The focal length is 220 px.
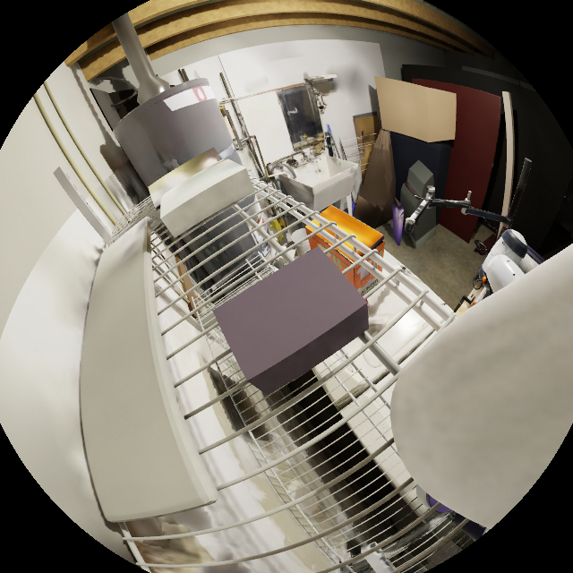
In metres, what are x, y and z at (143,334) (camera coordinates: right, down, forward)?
(-0.113, 0.038, 0.145)

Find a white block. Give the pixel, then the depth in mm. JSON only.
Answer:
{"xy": [223, 186], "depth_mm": 239}

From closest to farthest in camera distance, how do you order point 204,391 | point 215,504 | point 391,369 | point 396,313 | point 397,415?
point 397,415
point 391,369
point 215,504
point 204,391
point 396,313

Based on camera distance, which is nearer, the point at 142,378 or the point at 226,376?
the point at 142,378

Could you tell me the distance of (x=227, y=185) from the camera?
0.241 metres

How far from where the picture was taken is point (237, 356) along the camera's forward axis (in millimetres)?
102

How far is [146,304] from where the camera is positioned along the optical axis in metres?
0.166

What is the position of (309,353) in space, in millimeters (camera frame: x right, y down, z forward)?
(11, 33, 105)

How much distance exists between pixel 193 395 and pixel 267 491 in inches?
10.49

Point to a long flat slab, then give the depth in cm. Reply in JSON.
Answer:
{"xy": [132, 431], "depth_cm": 9.7}

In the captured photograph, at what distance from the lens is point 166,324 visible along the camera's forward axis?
0.483 meters

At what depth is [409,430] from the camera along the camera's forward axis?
0.056m

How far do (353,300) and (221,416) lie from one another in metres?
0.474

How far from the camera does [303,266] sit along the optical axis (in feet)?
0.391

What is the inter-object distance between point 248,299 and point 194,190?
0.205 m

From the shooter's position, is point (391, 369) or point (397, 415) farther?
point (391, 369)

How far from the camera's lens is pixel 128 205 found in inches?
25.45

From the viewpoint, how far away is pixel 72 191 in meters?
0.260

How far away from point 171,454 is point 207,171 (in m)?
0.333

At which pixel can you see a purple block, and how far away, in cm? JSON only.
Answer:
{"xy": [273, 330], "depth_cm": 10.5}
